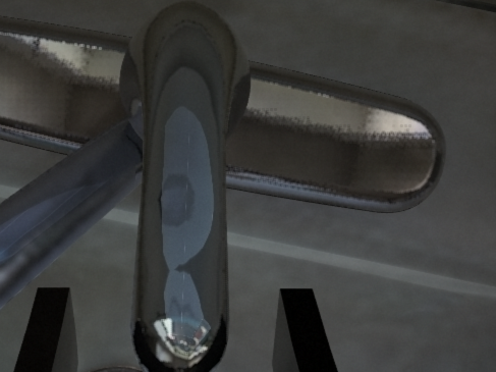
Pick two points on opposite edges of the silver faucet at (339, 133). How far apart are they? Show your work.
Real span ≈ 5.8 cm
Opposite edges: (324, 204), (351, 84)
Span in the image = √((351 − 324)² + (204 − 84)²) = 123 px
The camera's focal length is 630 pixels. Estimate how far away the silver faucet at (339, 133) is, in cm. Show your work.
Distance from the camera = focal length × real span / span in the image = 630 × 5.8 / 123 = 29.7 cm
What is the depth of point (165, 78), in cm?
15.8
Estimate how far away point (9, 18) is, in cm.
29.7
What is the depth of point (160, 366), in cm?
11.7
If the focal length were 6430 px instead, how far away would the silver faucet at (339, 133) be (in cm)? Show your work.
Distance from the camera = focal length × real span / span in the image = 6430 × 5.8 / 123 = 303.2 cm
